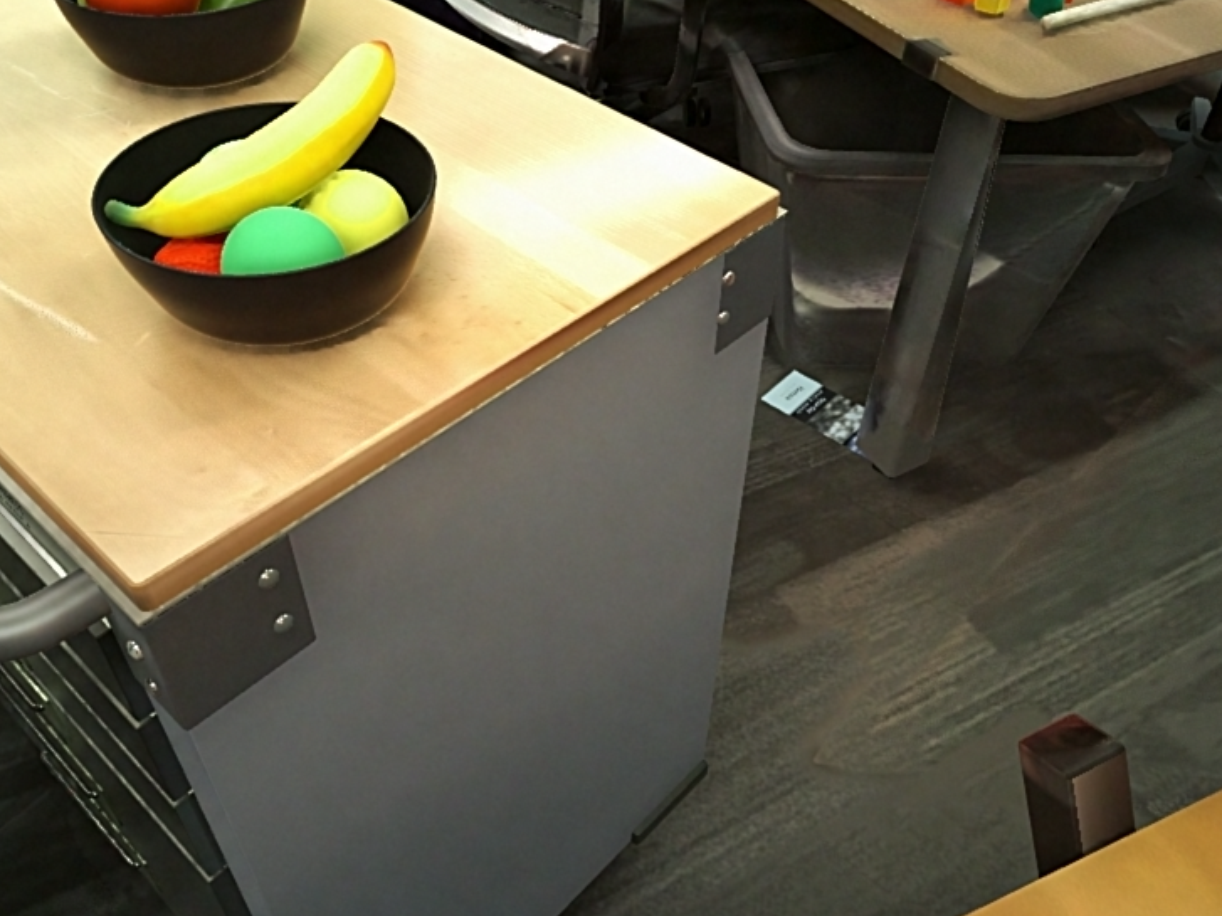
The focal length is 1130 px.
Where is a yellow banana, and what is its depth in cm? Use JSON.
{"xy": [234, 189], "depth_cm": 55.7}
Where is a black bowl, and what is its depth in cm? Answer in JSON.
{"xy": [261, 21], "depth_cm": 75.1}
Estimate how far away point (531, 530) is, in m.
0.702
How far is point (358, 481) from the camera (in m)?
0.552
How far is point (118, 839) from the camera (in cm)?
103.1
